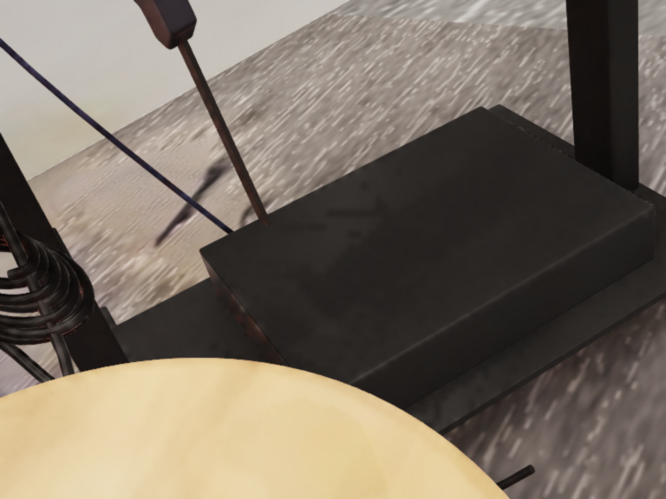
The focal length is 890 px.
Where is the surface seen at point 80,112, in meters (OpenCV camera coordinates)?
(-0.333, -0.181, 1.169)

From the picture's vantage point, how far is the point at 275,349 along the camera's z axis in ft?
3.42

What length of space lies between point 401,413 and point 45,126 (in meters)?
1.88

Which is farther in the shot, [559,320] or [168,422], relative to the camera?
[559,320]

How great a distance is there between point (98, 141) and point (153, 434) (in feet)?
5.52

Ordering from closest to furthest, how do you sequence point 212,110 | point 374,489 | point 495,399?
point 374,489, point 212,110, point 495,399

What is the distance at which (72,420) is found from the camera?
35.6cm

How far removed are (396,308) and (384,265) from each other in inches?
3.24

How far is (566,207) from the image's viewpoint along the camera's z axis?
1.12 m

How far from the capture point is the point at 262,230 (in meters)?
1.22

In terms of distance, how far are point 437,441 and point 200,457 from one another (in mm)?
87

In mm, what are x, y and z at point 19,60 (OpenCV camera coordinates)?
(-398, -241, 1126)

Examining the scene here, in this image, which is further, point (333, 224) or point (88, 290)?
point (333, 224)

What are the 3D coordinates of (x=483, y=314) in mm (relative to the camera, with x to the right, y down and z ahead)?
(173, 75, 1022)

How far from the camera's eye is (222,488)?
31.4 cm

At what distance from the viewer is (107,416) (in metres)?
0.35

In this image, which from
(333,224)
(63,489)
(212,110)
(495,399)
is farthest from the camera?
(333,224)

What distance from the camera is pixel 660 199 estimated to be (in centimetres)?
124.4

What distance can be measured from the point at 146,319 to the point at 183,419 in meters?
0.95

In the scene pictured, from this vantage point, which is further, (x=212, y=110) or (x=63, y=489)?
(x=212, y=110)

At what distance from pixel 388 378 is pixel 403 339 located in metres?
0.05

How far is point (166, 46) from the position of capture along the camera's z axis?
1.678ft

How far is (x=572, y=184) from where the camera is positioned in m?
1.15
